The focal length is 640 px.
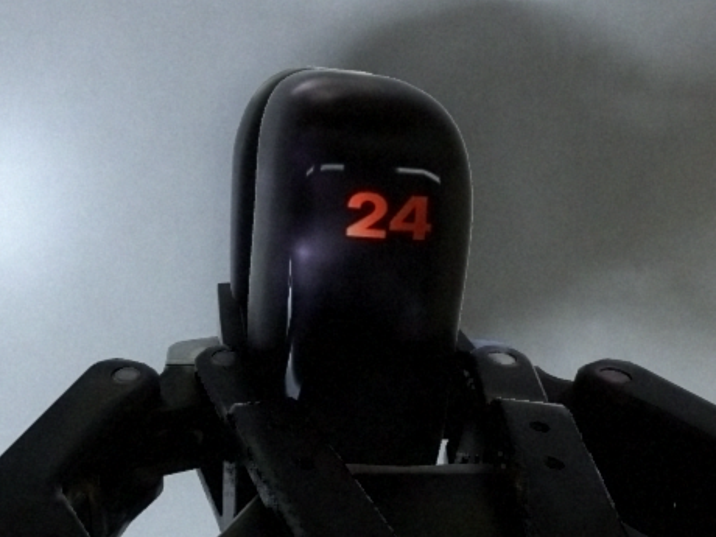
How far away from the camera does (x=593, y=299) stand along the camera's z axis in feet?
0.753

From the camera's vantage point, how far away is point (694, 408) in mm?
122

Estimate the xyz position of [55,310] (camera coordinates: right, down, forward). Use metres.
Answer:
(-0.096, 0.013, 0.187)

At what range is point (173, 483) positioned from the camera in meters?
0.220

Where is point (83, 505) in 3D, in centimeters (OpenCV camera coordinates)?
(-4.3, 3.7, 8.9)

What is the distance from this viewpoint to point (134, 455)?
0.107 m

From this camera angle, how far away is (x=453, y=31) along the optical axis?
0.618ft

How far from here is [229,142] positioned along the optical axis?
18.3cm

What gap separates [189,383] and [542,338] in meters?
0.144

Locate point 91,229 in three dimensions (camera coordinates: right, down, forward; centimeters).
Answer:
(-8.0, -1.2, 18.1)

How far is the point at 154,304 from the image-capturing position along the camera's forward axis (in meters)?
0.194

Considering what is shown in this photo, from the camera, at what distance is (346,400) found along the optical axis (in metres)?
0.119

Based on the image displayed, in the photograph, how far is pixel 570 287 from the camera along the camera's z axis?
226mm
